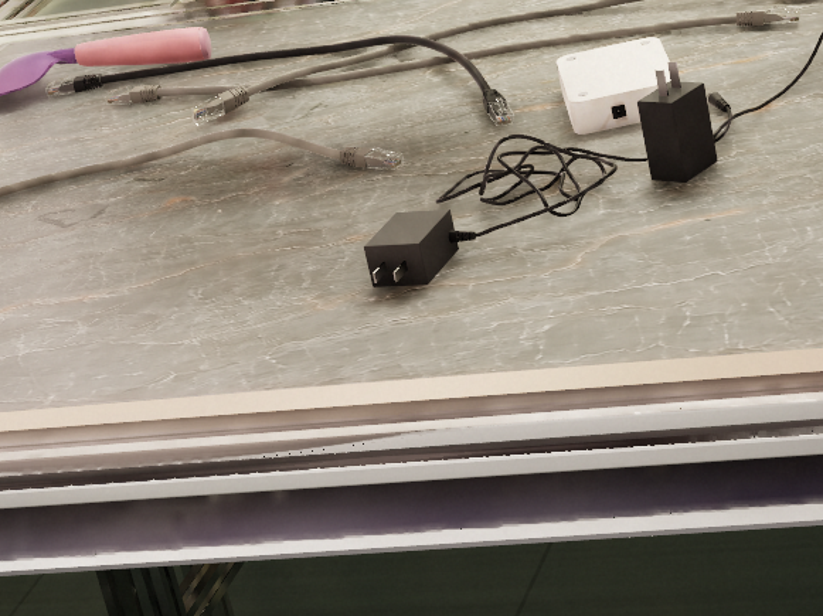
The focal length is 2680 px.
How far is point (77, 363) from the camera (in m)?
1.503
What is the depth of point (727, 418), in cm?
131.2
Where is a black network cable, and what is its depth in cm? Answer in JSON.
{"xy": [500, 105], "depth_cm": 172.3}
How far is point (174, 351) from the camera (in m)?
1.487
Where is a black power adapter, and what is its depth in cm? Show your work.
Pixel: (667, 122)
Edge pixels: (668, 82), (686, 181)
Size in the image = sqrt((686 - 668)^2 + (181 - 82)^2) = 101 px
Physical size ≈ 6.0 cm
Distance from the camera = focal length * physical size / size in the image = 2680 * 6.0 / 101 = 159.2 cm
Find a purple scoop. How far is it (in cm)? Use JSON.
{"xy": [101, 55], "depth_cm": 200.1}
